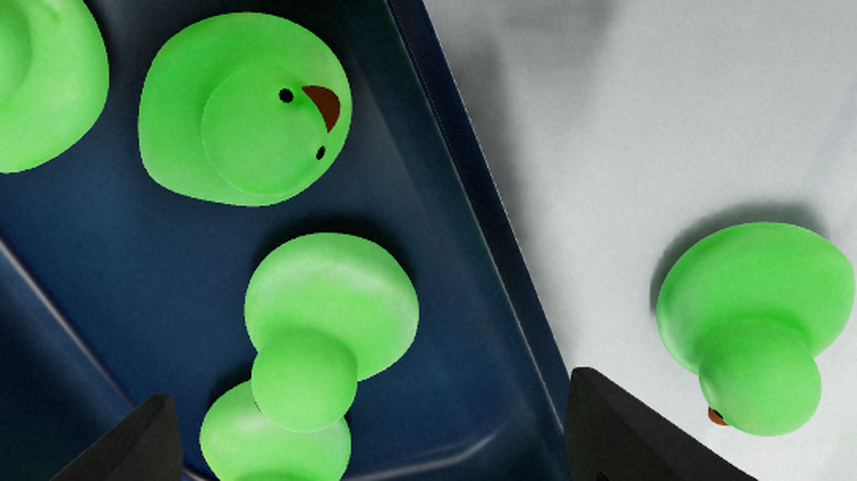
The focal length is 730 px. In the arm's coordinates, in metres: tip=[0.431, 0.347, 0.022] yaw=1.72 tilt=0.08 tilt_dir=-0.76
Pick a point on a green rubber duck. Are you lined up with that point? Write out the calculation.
Green rubber duck: at (742, 279)
Where the gripper would land: (387, 146)
Offset right in the image ≈ 0.090 m
Offset up in the image ≈ -0.030 m
Image right, in the arm's axes = (cos(yaw), sin(yaw)) = (cos(1.72), sin(1.72)) = (-0.149, 0.989)
Image up, in the arm's axes = (-sin(yaw), cos(yaw)) = (-0.989, -0.149)
Move = offset right × image right + offset up × image up = 0.090 × (-0.149, 0.989) + (-0.030) × (-0.989, -0.149) = (0.016, 0.093) m
New position = tip + move = (0.431, 0.347) + (0.016, 0.093) = (0.447, 0.440) m
Length of the move = √(0.016² + 0.093²) = 0.094 m
Lined up (within 0.02 m)? 0.094 ≥ 0.02, so no
